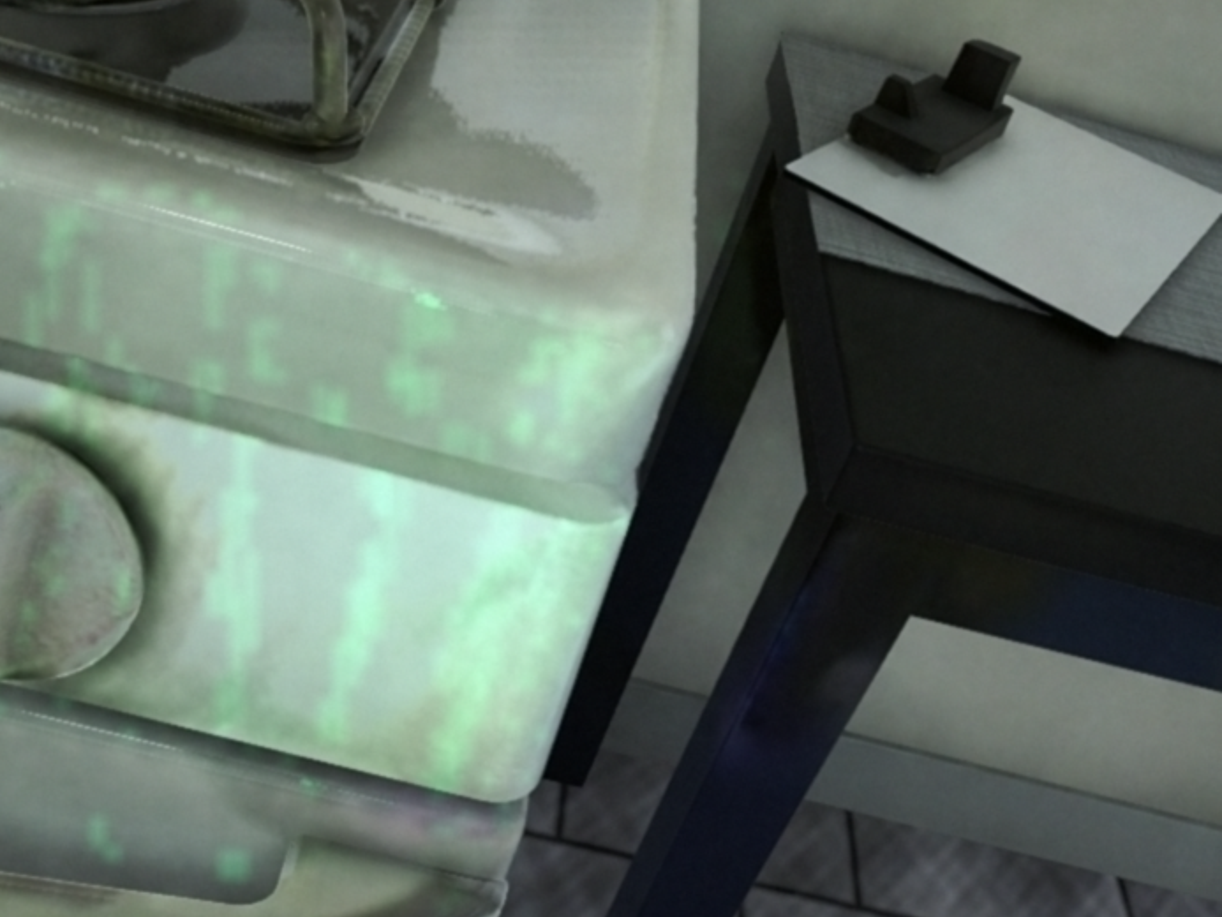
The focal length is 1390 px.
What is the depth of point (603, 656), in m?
1.273
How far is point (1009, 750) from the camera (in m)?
1.396
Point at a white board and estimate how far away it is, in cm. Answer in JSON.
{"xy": [1055, 194], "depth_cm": 84.5}
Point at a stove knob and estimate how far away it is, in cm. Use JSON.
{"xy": [64, 575], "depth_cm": 26.7}
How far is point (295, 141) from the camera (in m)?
0.293
